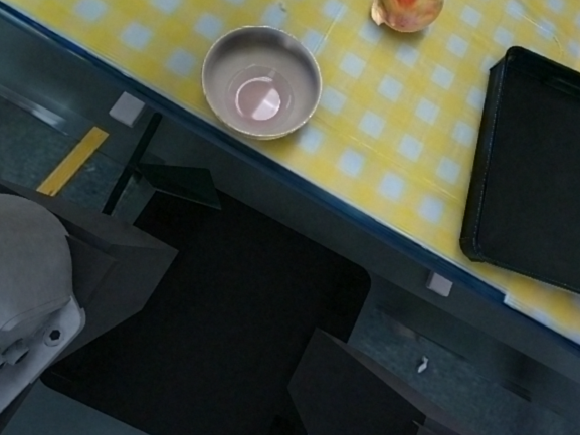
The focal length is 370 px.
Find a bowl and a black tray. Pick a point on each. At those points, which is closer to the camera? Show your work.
Bowl: at (242, 93), depth ≈ 40.4 cm
Black tray: at (539, 195), depth ≈ 46.2 cm
Depths: 40.4 < 46.2
Answer: bowl
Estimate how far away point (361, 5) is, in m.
0.47
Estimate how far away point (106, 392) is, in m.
0.87
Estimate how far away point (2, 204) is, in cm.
29.5
